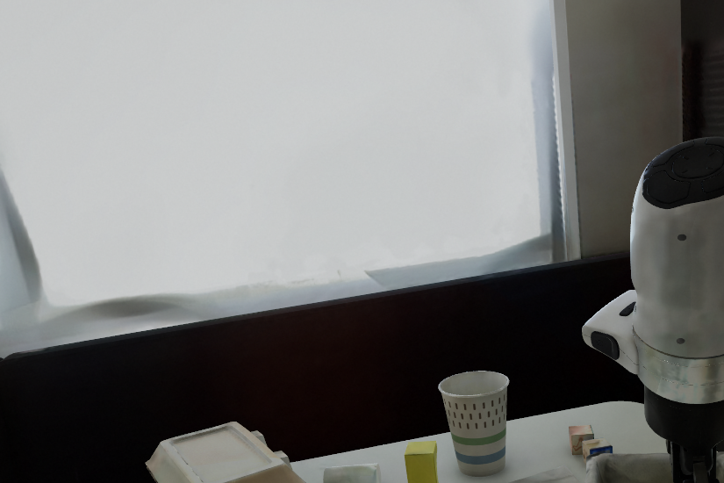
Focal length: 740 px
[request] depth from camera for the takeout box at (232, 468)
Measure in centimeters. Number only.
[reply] 85.5
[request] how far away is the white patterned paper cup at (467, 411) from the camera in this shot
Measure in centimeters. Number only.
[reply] 88.7
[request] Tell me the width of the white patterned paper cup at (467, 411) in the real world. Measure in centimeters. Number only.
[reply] 7.1
